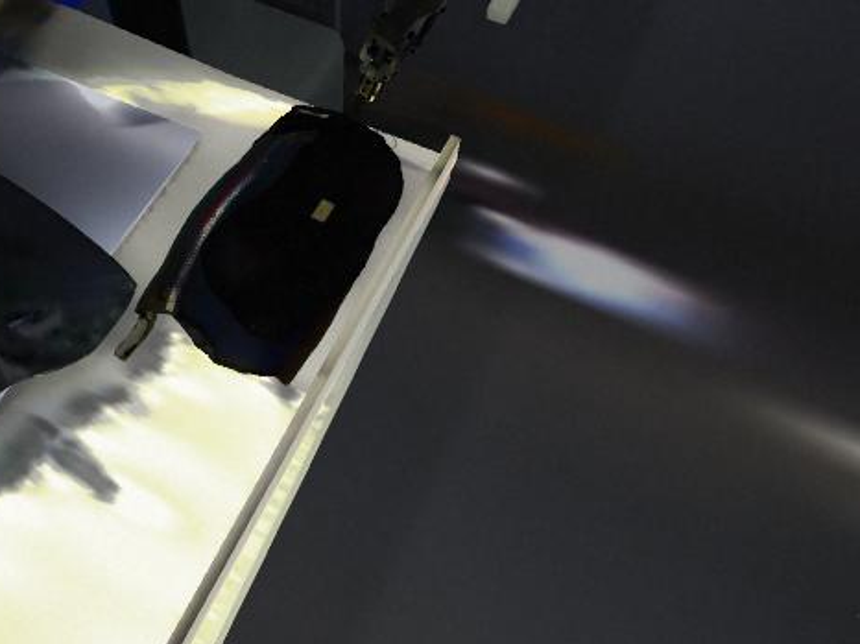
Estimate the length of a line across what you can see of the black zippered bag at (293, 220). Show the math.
True size ≈ 13.5 cm
Edges: (251, 197), (365, 260)
Apparent size = sqrt((365 - 251)^2 + (260 - 197)^2) = 130 px
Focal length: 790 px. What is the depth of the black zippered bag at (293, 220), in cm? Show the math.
Depth = focal length * true size / apparent size = 790 * 13.5 / 130 = 82.0 cm
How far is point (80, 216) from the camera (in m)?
0.814
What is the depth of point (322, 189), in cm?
81.5
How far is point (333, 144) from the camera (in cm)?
84.3
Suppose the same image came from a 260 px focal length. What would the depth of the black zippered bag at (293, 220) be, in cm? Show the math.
Depth = focal length * true size / apparent size = 260 * 13.5 / 130 = 27.0 cm
